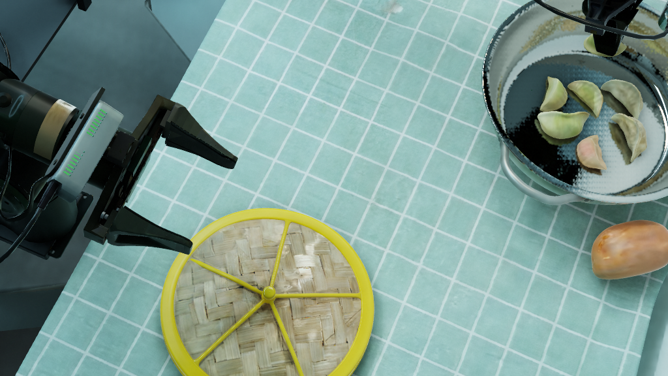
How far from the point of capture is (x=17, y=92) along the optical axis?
86.6 centimetres

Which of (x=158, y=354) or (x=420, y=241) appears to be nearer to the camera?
(x=158, y=354)

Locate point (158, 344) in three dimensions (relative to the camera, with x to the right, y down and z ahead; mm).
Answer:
(-179, 160, 1022)

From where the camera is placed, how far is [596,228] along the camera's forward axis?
3.680 ft

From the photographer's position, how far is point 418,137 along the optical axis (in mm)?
1152

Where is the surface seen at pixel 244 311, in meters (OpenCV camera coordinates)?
(-0.091, 0.124, 1.009)

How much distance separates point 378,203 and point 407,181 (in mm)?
45

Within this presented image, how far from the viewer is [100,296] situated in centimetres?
104.0

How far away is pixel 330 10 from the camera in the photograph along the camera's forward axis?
122.5 centimetres

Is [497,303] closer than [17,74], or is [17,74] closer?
[497,303]

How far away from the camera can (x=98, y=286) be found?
104.4 centimetres

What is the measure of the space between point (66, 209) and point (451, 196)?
41.8cm

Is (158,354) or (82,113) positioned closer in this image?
(82,113)

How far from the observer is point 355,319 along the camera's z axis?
3.380 ft

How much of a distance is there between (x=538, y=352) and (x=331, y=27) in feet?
1.50

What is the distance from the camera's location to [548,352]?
1.05m

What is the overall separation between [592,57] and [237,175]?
0.46 metres
